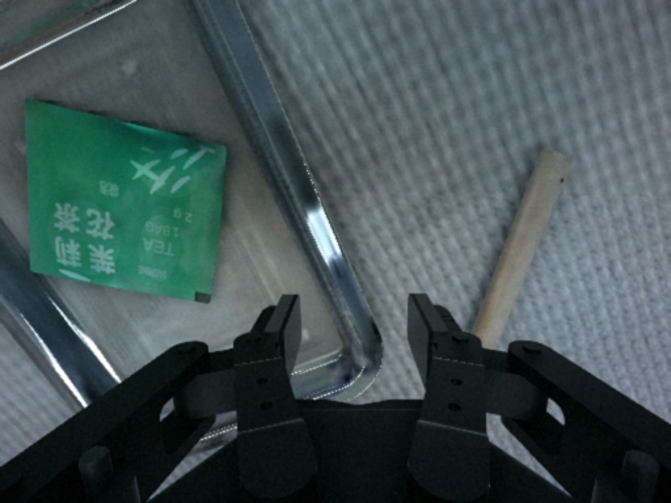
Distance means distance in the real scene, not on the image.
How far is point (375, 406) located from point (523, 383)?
0.045 meters

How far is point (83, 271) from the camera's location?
0.687 feet

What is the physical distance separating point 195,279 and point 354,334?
0.094m

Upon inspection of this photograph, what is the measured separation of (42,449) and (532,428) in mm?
115

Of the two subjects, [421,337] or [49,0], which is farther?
[49,0]

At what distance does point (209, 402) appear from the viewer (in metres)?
0.108

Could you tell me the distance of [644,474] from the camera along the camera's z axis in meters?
0.066

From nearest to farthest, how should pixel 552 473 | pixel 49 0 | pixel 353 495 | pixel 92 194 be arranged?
1. pixel 353 495
2. pixel 552 473
3. pixel 49 0
4. pixel 92 194

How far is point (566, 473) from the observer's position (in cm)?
8.8

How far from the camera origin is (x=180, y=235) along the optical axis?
0.654 feet

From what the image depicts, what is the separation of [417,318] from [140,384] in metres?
0.090

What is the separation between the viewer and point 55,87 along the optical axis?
183mm

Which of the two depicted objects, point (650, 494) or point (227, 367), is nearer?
point (650, 494)

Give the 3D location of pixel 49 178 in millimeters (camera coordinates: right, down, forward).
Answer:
(-147, -37, 191)

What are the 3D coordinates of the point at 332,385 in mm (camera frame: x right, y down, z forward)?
(-2, 80, 222)

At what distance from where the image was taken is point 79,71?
0.593ft

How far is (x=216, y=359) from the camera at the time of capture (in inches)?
4.44
